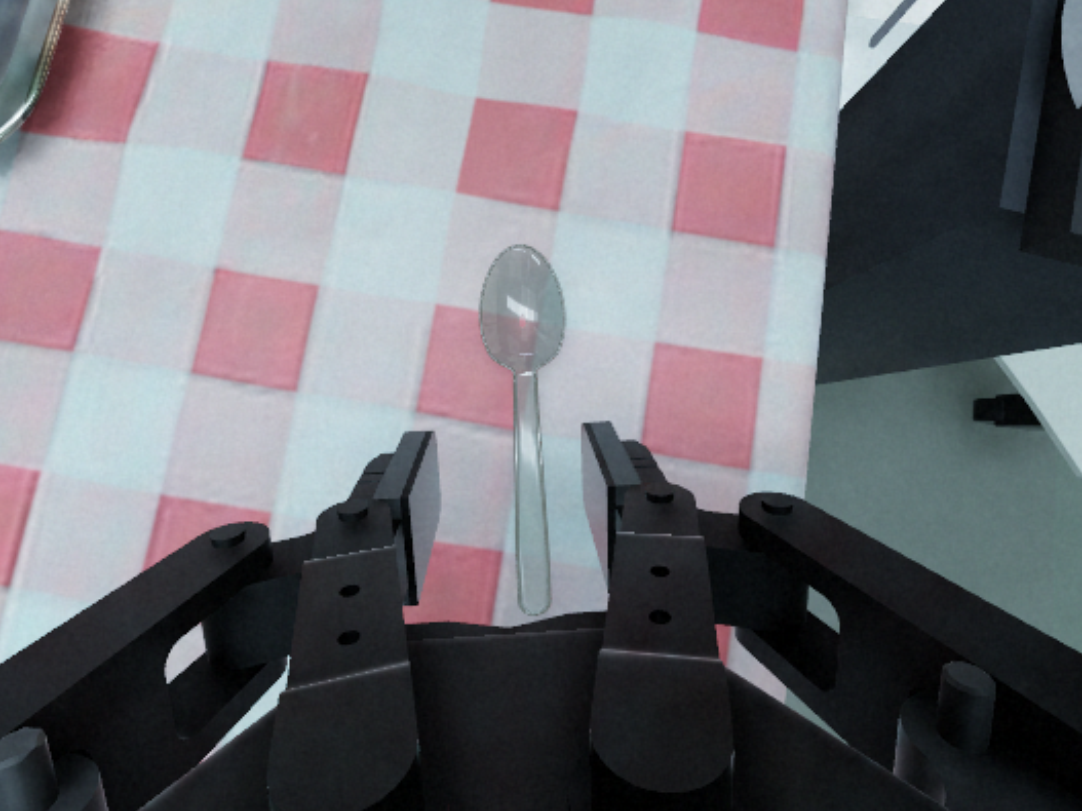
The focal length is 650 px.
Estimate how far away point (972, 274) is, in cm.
31.3
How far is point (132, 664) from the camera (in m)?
0.080
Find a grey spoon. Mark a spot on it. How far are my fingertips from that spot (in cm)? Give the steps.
Where the fingertips would meet: at (510, 476), depth ~ 15.0 cm
Grey spoon: at (541, 300), depth ~ 23.3 cm
Ahead = object depth - fingertip depth = 23.3 - 15.0 = 8.3 cm
Right of the fingertips ~ 0.6 cm
Down from the fingertips ~ -4.5 cm
Total distance = sqrt(ahead**2 + right**2 + down**2) = sqrt(8.3**2 + 0.6**2 + (-4.5)**2) = 9.5 cm
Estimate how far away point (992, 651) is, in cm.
7.3
